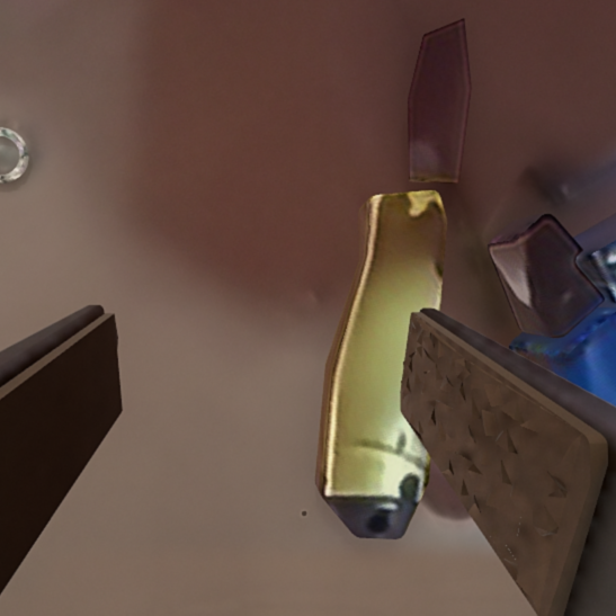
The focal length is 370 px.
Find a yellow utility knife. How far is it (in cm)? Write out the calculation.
Position in the image: (402, 279)
Edge pixels: (368, 538), (392, 193)
Apparent size = √((392 − 368)² + (538 − 193)²) = 346 px
Real size ≈ 13.4 cm
Depth = focal length × real size / apparent size = 370 × 13.4 / 346 = 14.3 cm
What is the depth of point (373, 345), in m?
0.14
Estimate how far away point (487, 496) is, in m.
0.06
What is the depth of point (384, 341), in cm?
14.2
